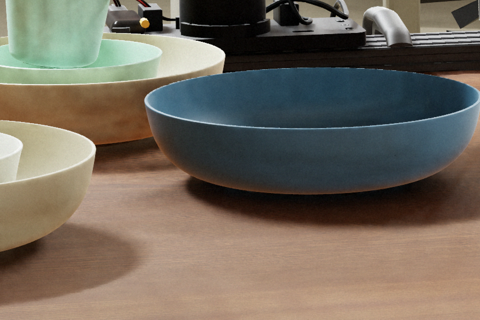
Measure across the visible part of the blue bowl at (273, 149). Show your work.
Physical size ≈ 18.8 cm
Edge pixels: (151, 132), (474, 132)
Apparent size = 474 - 151 = 323 px
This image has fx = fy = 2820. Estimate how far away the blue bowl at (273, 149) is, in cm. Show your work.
Depth = focal length · physical size / apparent size = 2820 · 18.8 / 323 = 164.1 cm
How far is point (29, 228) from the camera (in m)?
1.48
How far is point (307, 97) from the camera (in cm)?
177.9
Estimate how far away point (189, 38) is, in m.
2.00
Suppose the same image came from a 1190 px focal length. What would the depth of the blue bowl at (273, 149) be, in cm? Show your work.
Depth = focal length · physical size / apparent size = 1190 · 18.8 / 323 = 69.3 cm
